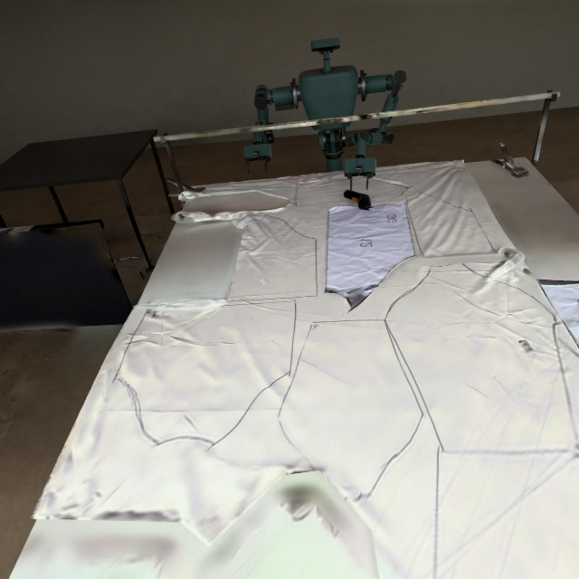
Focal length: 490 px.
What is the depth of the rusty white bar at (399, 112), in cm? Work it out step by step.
Physical span ~ 201.9 cm
Endpoints: (153, 140), (559, 94)
Span in pixels = sqrt((559 - 153)**2 + (140 - 94)**2) = 409 px
Depth = focal length * physical span / span in pixels = 490 * 201.9 / 409 = 241.9 cm
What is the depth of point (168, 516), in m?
1.223
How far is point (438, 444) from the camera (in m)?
1.292
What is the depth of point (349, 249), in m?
2.100
